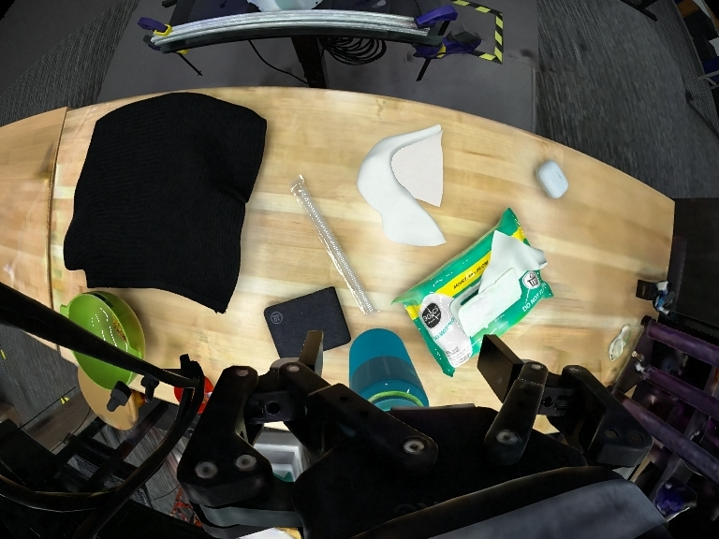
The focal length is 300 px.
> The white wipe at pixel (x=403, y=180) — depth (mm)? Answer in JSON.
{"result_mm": 438}
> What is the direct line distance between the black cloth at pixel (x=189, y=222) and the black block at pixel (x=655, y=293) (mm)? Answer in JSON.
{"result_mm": 928}
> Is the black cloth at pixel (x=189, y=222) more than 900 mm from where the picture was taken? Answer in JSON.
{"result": false}
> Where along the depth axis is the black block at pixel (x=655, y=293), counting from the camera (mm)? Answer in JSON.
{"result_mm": 440}
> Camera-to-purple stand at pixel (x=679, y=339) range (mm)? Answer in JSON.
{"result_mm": 369}
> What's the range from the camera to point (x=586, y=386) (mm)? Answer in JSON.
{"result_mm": 89}
